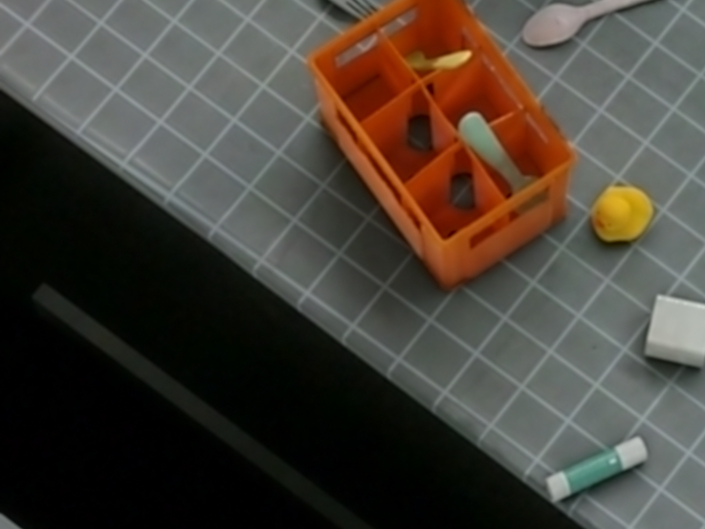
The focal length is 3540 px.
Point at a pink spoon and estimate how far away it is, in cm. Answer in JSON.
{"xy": [563, 23], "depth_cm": 299.4}
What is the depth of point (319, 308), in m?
2.931
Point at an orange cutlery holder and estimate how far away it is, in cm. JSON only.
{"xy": [357, 98], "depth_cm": 297.6}
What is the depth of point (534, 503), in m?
3.699
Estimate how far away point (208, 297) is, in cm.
374.9
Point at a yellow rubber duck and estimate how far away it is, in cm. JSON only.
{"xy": [611, 220], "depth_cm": 291.8}
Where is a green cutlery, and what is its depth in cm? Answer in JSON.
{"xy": [479, 143], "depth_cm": 284.8}
